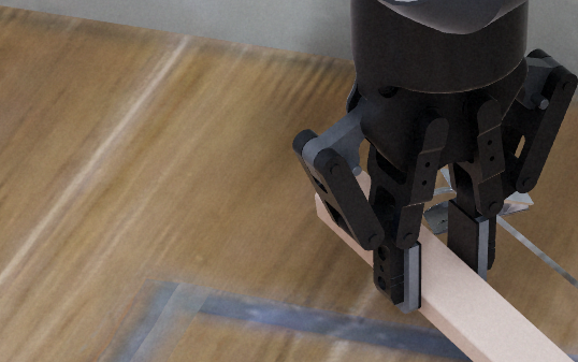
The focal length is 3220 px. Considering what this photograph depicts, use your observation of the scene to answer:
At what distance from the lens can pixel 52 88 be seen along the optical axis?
1.70m

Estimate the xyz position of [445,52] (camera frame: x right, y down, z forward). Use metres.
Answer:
(0.064, -0.053, 1.321)

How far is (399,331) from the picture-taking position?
4.960ft

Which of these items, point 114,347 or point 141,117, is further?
point 141,117

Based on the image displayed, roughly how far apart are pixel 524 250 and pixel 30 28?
0.34 metres

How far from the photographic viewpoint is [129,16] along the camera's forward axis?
175.2 centimetres

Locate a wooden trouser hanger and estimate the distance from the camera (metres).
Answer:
[453, 287], 1.417 metres

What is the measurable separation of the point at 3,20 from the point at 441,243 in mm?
408

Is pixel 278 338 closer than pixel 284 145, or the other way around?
pixel 278 338

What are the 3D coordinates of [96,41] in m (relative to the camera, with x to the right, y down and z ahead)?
(-0.104, -0.075, 1.740)

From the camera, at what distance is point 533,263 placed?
5.096 feet

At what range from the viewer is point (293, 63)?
1714 millimetres

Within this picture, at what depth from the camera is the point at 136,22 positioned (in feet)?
5.75

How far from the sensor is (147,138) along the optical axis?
1659mm

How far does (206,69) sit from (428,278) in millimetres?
324

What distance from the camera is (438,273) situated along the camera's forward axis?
1425 millimetres

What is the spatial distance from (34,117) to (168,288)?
17.3 centimetres
